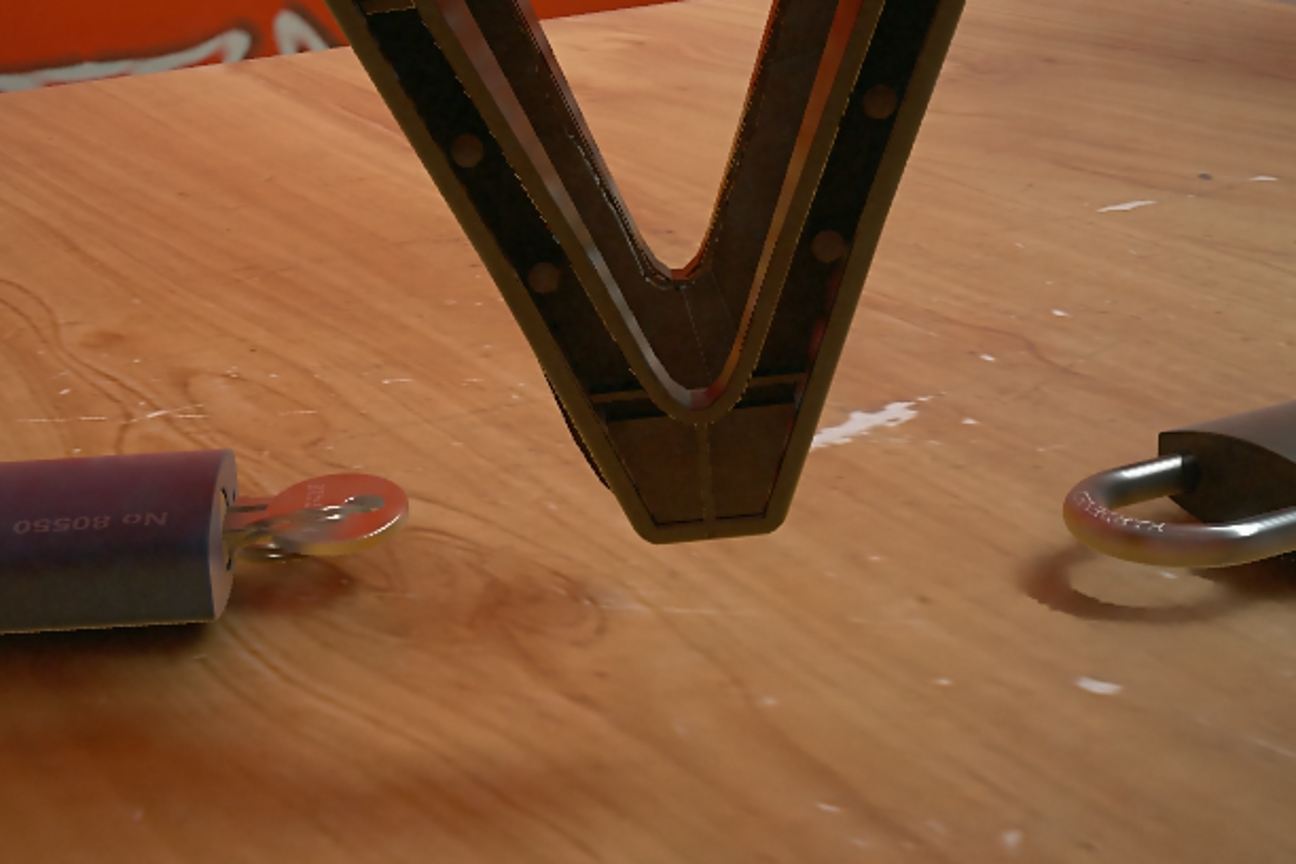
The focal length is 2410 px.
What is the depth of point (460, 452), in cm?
33.9
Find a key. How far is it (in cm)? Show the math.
Pixel: (312, 505)
Opposite edges: (222, 529), (408, 505)
Size in pixels = √((408 - 222)² + (529 - 505)²) = 188 px
Physical size ≈ 2.2 cm
Depth = focal length · physical size / size in pixels = 2410 · 2.2 / 188 = 28.2 cm
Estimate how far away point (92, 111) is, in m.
0.61
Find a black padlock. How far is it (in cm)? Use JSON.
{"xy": [1271, 496], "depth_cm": 27.7}
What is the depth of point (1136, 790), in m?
0.23
